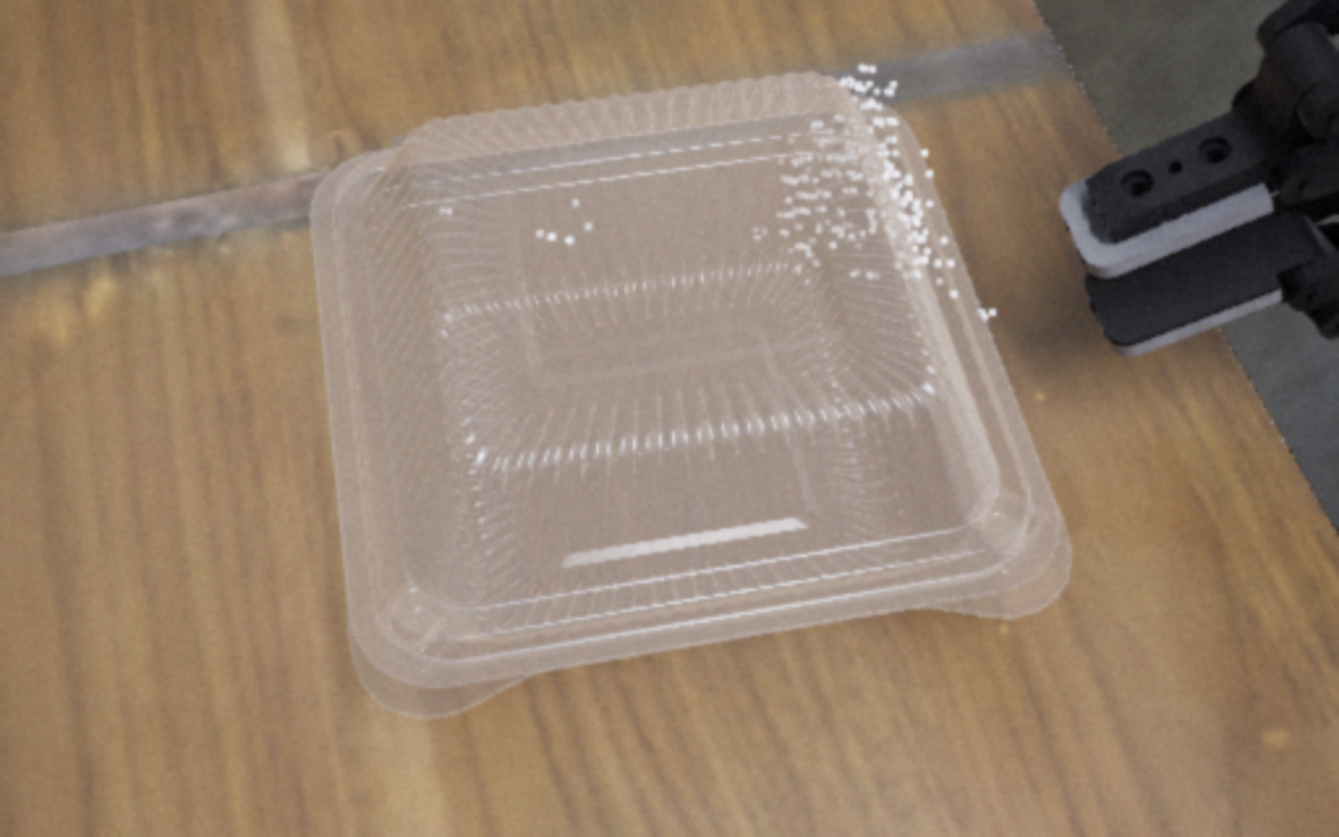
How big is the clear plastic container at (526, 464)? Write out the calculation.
True size ≈ 14.3 cm
Edges: (332, 436), (985, 323)
Size in the image = √((985 - 332)² + (436 - 323)²) = 663 px
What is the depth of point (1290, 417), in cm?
118.5
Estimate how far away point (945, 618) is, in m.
0.359
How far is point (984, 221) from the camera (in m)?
0.424
